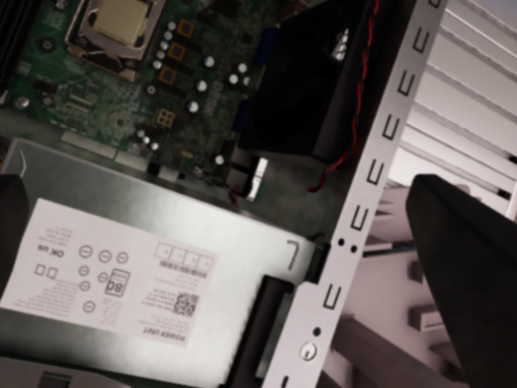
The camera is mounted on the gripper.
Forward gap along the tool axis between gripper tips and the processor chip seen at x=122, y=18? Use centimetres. 22.4 cm
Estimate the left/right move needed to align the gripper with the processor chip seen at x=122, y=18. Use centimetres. Left by 6.6 cm
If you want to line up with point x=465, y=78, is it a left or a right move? Right
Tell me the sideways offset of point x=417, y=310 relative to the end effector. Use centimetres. Right by 19.3 cm
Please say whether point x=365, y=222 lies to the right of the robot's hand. Yes
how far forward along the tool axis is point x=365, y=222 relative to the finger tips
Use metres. 0.070 m
